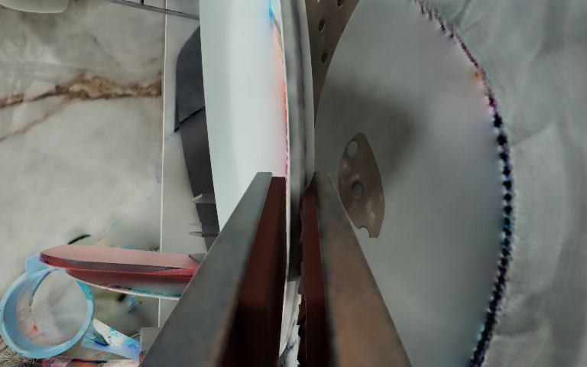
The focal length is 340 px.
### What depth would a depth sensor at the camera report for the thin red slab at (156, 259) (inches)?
Along the camera's viewing axis, the thin red slab at (156, 259) is 12.2 in out.

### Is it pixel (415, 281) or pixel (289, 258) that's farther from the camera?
Between pixel (415, 281) and pixel (289, 258), the one lying at greater depth is pixel (415, 281).

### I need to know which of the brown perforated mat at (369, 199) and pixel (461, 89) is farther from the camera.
Of the brown perforated mat at (369, 199) and pixel (461, 89), the one sitting further away is the brown perforated mat at (369, 199).

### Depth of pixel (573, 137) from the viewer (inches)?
The distance between the lens and pixel (573, 137) is 4.1 in.

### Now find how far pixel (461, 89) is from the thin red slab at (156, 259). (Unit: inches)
The thin red slab at (156, 259) and pixel (461, 89) sit about 11.1 in from each other.

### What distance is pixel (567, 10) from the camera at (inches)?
Pixel (567, 10) has a depth from the camera of 4.2 in.

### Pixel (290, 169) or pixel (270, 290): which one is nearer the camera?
Of pixel (290, 169) and pixel (270, 290), the lower depth value goes to pixel (270, 290).

